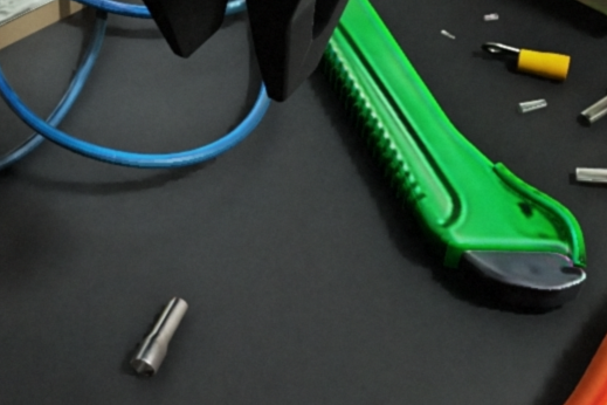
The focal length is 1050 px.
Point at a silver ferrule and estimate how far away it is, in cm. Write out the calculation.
Position in the image: (157, 351)
Edges: (139, 373), (181, 299)
Size in the image = √((181 - 139)² + (373 - 299)²) = 85 px
Physical size ≈ 2.1 cm
Distance = focal length · physical size / size in the image = 1050 · 2.1 / 85 = 25.9 cm
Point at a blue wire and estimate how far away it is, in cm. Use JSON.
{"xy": [213, 152], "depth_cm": 29.0}
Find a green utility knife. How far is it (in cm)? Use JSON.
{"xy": [370, 90], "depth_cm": 30.6}
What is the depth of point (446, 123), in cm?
29.8
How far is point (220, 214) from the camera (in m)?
0.292
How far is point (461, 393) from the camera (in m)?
0.256
